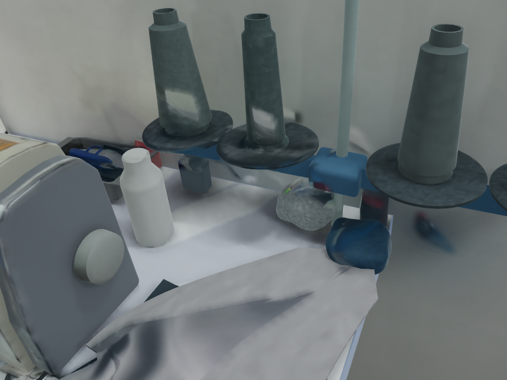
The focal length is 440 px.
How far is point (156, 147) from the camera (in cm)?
64.3
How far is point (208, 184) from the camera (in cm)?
76.4
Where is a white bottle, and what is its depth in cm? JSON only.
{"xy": [148, 231], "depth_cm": 63.8}
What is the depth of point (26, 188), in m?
0.417
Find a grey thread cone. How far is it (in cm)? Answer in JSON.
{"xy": [177, 110], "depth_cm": 62.8}
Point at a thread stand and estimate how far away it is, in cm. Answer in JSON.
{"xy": [358, 169], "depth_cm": 57.2}
